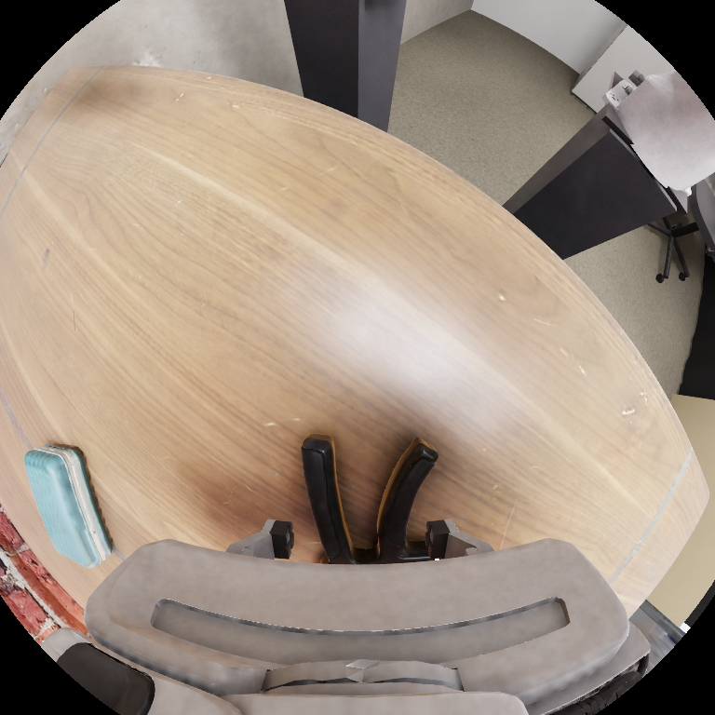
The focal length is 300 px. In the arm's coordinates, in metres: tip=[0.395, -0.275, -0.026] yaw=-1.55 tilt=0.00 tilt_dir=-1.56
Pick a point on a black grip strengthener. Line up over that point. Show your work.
Black grip strengthener: at (325, 484)
Where the gripper would land: (359, 503)
Error right in the image ≈ -0.020 m
Error up in the image ≈ 0.026 m
Image right, in the arm's axes = (cos(yaw), sin(yaw)) = (cos(-1.55), sin(-1.55)) = (0.021, -1.000)
Image up, in the arm's axes = (-sin(yaw), cos(yaw)) = (1.000, 0.021)
Move = error right × image right + error up × image up = -0.020 × (0.021, -1.000) + 0.026 × (1.000, 0.021) = (0.026, 0.021) m
Goal = tip + move = (0.395, -0.275) + (0.026, 0.021) = (0.421, -0.254) m
Distance to move = √(0.026² + 0.021²) = 0.033 m
Lined up already (within 0.02 m)? 0.033 ≥ 0.02, so no
